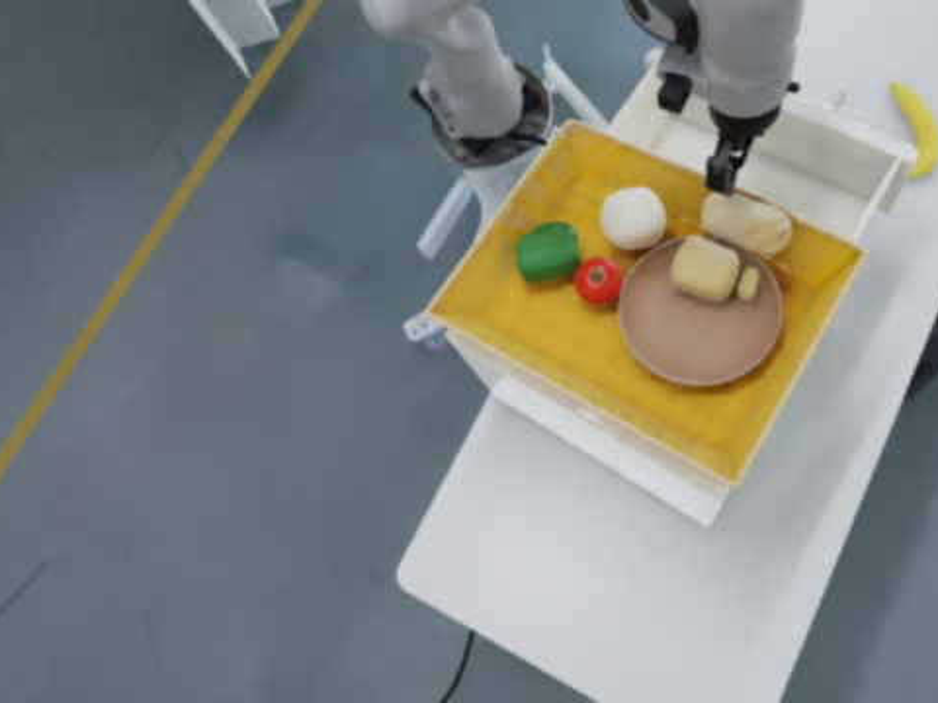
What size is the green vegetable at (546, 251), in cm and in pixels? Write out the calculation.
True size ≈ 8.0 cm
Endpoints: (516, 257), (578, 245)
Size in pixels = √((578 − 516)² + (257 − 245)²) = 63 px
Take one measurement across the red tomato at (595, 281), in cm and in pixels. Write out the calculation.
True size ≈ 6.0 cm
Endpoints: (575, 281), (622, 281)
Size in pixels = 622 − 575 = 47 px
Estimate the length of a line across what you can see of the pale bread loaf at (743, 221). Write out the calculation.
True size ≈ 11.2 cm
Endpoints: (703, 206), (791, 239)
Size in pixels = √((791 − 703)² + (239 − 206)²) = 94 px
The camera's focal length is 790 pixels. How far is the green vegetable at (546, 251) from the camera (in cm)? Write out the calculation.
Distance = focal length × true size ÷ size in pixels = 790 × 8.0 ÷ 63 = 100.3 cm
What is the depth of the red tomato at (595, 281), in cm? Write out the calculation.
Distance = focal length × true size ÷ size in pixels = 790 × 6.0 ÷ 47 = 100.9 cm
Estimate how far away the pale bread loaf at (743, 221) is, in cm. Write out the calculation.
Distance = focal length × true size ÷ size in pixels = 790 × 11.2 ÷ 94 = 94.1 cm
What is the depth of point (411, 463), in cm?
211.9
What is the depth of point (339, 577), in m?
2.057
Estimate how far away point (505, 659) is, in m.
1.923
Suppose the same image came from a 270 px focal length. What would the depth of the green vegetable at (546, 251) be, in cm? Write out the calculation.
Distance = focal length × true size ÷ size in pixels = 270 × 8.0 ÷ 63 = 34.3 cm
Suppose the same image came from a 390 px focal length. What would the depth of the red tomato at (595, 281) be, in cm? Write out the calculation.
Distance = focal length × true size ÷ size in pixels = 390 × 6.0 ÷ 47 = 49.8 cm
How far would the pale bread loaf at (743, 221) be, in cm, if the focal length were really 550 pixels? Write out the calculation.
Distance = focal length × true size ÷ size in pixels = 550 × 11.2 ÷ 94 = 65.5 cm
